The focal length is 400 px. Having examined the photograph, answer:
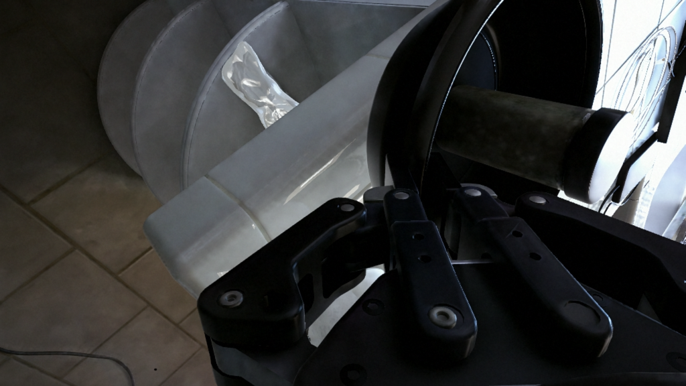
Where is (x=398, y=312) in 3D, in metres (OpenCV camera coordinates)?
(0.012, 0.026, 0.086)

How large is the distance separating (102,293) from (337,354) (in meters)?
1.300

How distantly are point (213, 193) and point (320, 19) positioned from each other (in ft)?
1.132

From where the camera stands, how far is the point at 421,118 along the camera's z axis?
14.8 centimetres

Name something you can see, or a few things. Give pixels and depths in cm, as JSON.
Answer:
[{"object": "plastic packet", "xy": [260, 92], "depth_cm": 54.0}]

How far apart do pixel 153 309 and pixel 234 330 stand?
1.366 meters

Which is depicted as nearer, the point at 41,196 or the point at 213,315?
the point at 213,315

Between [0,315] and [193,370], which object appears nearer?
[0,315]

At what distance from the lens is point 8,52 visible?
2.731ft

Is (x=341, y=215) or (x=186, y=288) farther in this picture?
(x=186, y=288)

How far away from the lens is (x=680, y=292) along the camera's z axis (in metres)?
0.086

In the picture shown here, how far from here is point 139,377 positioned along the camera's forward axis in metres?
1.329

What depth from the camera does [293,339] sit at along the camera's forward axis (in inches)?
3.35

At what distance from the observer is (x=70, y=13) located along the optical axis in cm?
87.3

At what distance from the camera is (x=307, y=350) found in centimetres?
8.5

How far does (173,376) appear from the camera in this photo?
1421 mm

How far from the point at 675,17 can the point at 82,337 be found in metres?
1.536

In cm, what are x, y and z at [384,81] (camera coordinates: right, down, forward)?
(2.0, -5.3, 18.9)
